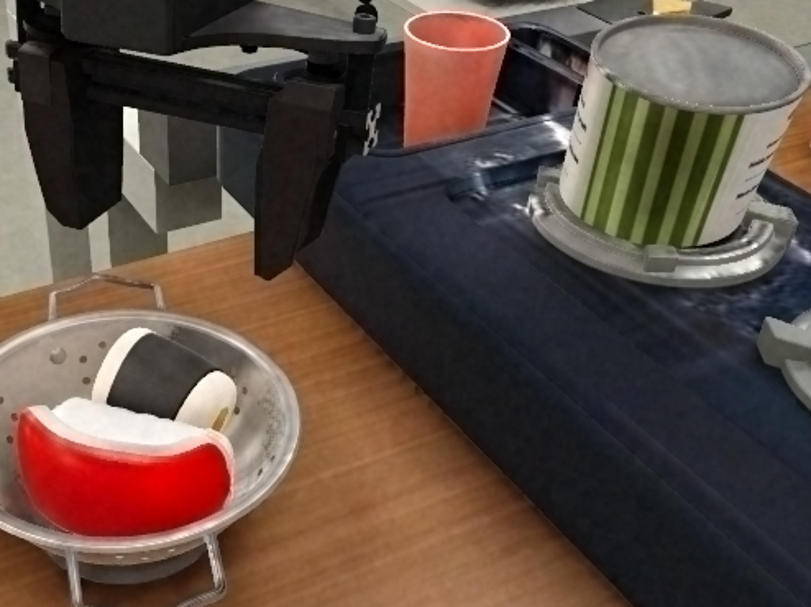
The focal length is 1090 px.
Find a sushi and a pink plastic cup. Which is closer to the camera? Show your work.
Sushi: at (160, 381), depth ≈ 30.1 cm
Pink plastic cup: at (463, 53), depth ≈ 42.2 cm
Compare the depths: 30.1 < 42.2
Closer: sushi
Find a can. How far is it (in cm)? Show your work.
Pixel: (726, 102)
Endpoints: (577, 106), (774, 153)
Size in pixels = sqrt((774 - 577)^2 + (153 - 106)^2) = 203 px
Actual size ≈ 6.1 cm
Distance from the camera = focal length * actual size / size in pixels = 1090 * 6.1 / 203 = 32.8 cm
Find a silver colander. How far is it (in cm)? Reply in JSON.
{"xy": [40, 353], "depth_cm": 32.7}
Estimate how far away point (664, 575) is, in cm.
28.1
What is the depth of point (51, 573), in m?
0.30
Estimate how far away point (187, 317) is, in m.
0.33
